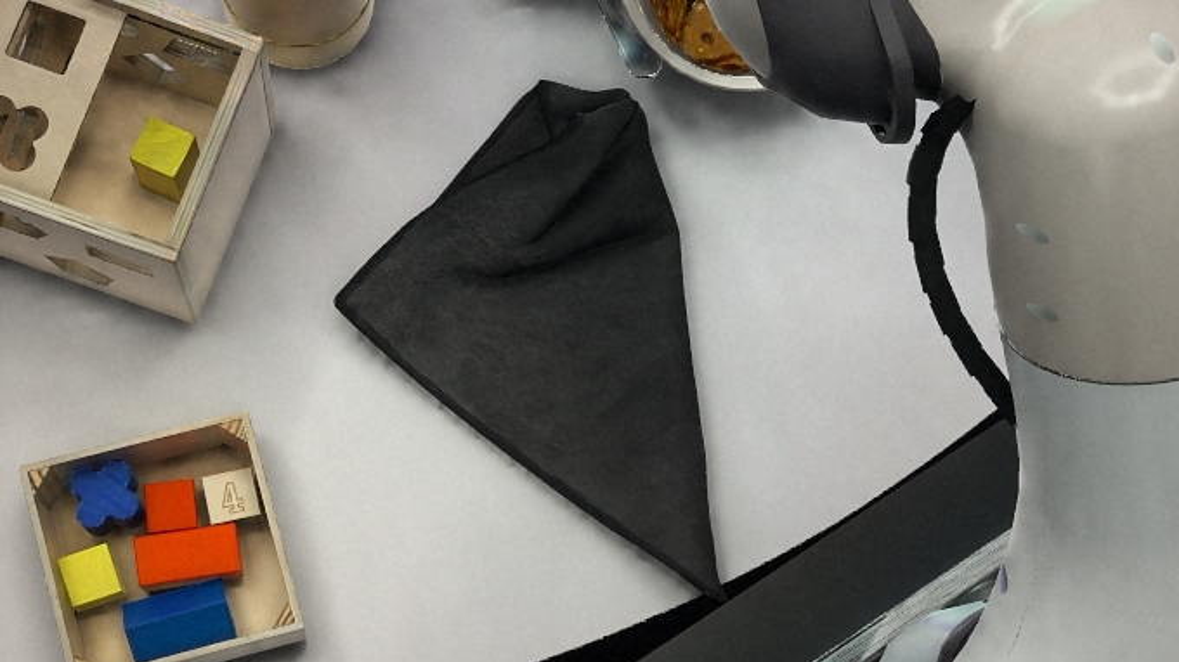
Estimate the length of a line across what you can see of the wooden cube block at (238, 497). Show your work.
Actual size: about 3.0 cm
Opposite edges: (206, 504), (258, 493)
Size in the image = sqrt((258 - 206)^2 + (504 - 493)^2) = 53 px
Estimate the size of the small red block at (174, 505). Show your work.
Actual size: about 3.1 cm
Opposite edges: (145, 509), (199, 503)
Size in the image = sqrt((199 - 145)^2 + (509 - 503)^2) = 54 px
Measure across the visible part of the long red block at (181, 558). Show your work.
Actual size: about 5.9 cm
Opposite edges: (137, 565), (240, 549)
Size in the image = sqrt((240 - 137)^2 + (565 - 549)^2) = 104 px
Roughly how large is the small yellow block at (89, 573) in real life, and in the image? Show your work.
Actual size: about 3.3 cm
Opposite edges: (82, 551), (100, 604)
Size in the image = sqrt((100 - 82)^2 + (604 - 551)^2) = 56 px
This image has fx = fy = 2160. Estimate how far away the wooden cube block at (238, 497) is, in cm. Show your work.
Depth = focal length * actual size / size in the image = 2160 * 3.0 / 53 = 122.3 cm
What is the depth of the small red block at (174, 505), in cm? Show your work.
Depth = focal length * actual size / size in the image = 2160 * 3.1 / 54 = 124.0 cm
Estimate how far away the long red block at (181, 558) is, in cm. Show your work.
Depth = focal length * actual size / size in the image = 2160 * 5.9 / 104 = 122.5 cm
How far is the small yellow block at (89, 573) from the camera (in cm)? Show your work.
Depth = focal length * actual size / size in the image = 2160 * 3.3 / 56 = 127.3 cm
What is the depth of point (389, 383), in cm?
131.7
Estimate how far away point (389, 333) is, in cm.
130.4
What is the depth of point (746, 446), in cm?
133.9
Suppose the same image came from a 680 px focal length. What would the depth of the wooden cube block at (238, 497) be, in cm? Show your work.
Depth = focal length * actual size / size in the image = 680 * 3.0 / 53 = 38.5 cm
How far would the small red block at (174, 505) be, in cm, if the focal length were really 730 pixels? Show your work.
Depth = focal length * actual size / size in the image = 730 * 3.1 / 54 = 41.9 cm
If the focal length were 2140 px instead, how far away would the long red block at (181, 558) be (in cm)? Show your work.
Depth = focal length * actual size / size in the image = 2140 * 5.9 / 104 = 121.4 cm
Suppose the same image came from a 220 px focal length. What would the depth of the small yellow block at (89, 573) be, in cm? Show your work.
Depth = focal length * actual size / size in the image = 220 * 3.3 / 56 = 13.0 cm
